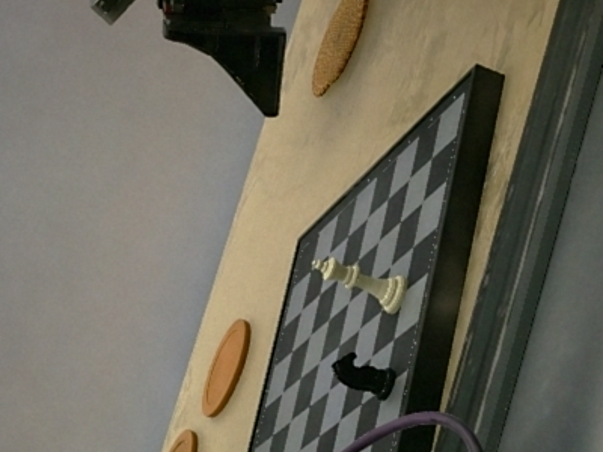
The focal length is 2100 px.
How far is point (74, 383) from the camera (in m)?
2.00
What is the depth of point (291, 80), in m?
2.01
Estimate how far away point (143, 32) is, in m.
2.08
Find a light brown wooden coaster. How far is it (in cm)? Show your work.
Pixel: (219, 397)
Edge pixels: (207, 417), (245, 321)
Size in pixels = sqrt((245 - 207)^2 + (417 - 321)^2) = 103 px
True size: about 9.0 cm
Distance = focal length * true size / size in pixels = 2100 * 9.0 / 103 = 183.5 cm
